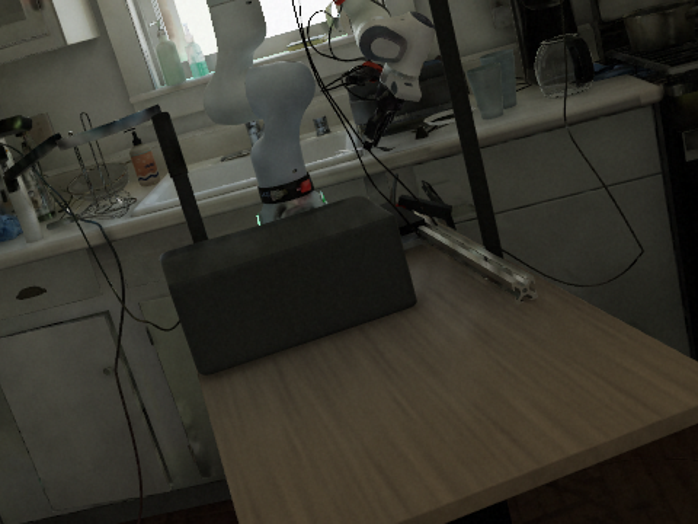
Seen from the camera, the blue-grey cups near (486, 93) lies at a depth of two hundred twenty-three centimetres.
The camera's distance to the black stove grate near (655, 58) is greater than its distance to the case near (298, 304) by seventy-six centimetres.
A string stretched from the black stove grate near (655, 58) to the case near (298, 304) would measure one hundred thirty centimetres.
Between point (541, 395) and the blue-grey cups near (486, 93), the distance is one hundred twenty-three centimetres.
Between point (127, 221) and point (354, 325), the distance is ninety-five centimetres.
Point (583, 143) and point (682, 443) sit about eighty-two centimetres from each other.
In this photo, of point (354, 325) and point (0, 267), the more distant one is point (0, 267).
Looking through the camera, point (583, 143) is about two hundred nineteen centimetres away.
